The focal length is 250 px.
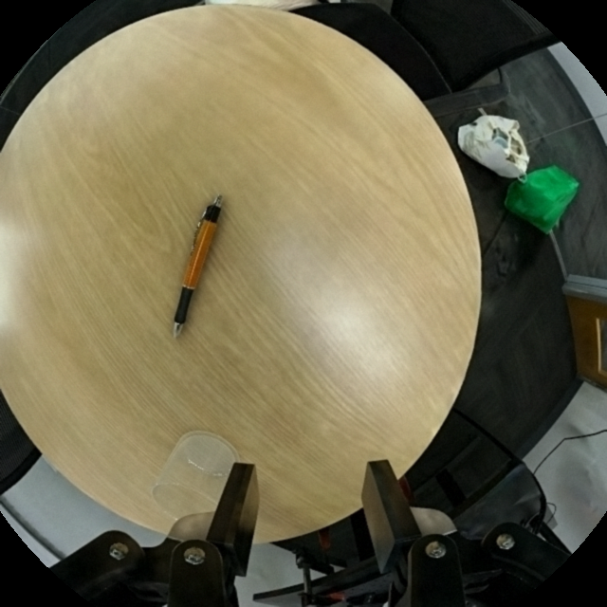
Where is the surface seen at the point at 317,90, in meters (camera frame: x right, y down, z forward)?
(0.014, -0.216, 0.193)

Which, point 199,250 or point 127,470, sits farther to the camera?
point 127,470

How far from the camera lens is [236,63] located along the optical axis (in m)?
0.182

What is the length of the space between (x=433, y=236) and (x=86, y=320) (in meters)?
0.400

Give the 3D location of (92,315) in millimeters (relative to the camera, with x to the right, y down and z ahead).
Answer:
(-248, 14, 225)

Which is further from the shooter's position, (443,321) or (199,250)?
(443,321)

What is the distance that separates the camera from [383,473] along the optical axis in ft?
0.224

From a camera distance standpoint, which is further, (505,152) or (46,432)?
(505,152)

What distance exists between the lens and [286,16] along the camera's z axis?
0.167 m

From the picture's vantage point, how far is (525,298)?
1.014m

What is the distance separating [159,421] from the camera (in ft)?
0.825

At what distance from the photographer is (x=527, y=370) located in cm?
110.1

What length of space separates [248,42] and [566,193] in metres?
1.357

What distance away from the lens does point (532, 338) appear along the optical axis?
1062 millimetres

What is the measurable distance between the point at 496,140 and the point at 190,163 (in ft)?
4.121

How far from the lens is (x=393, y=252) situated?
226mm

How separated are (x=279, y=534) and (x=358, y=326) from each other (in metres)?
0.385
